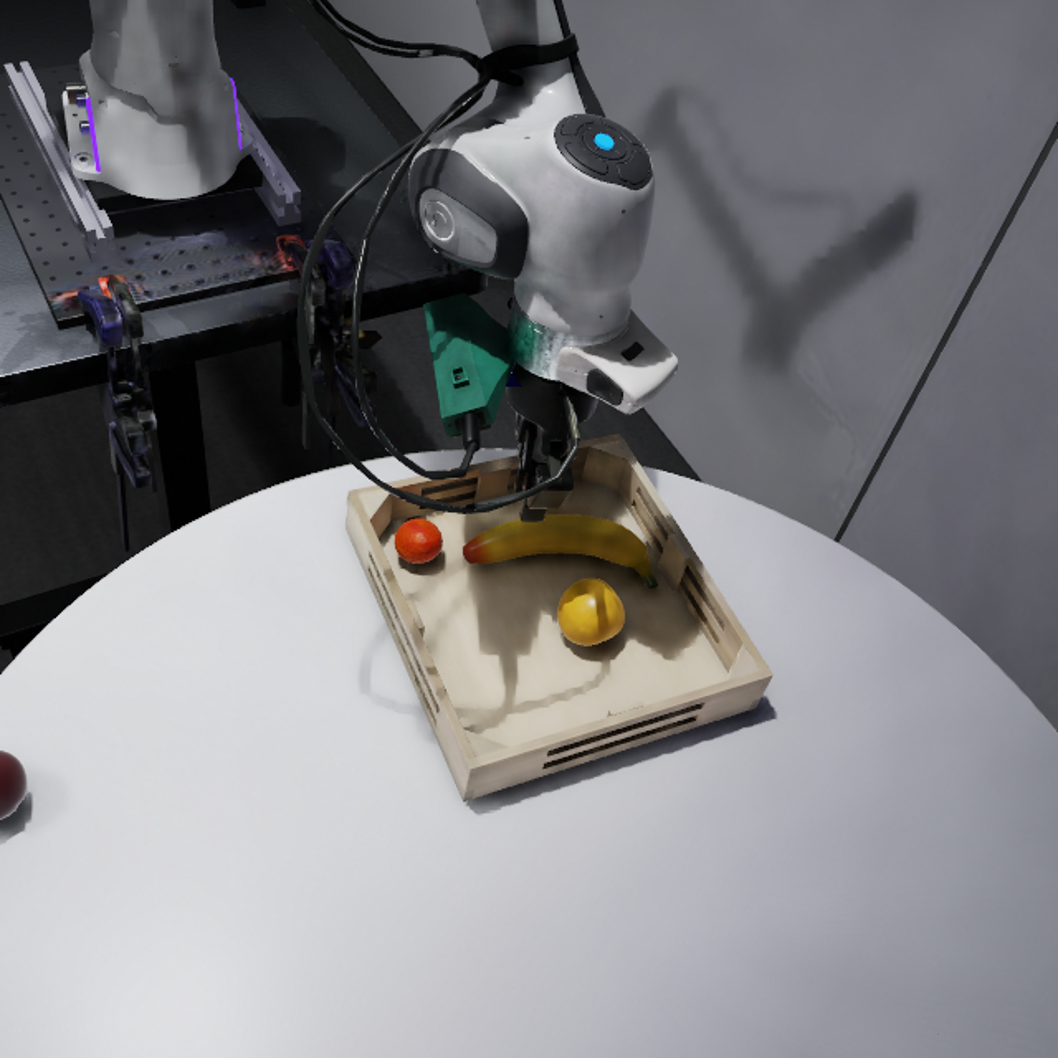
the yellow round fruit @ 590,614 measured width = 2.2 inches
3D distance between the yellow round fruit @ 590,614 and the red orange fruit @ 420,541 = 6.5 inches
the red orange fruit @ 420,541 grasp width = 1.7 inches
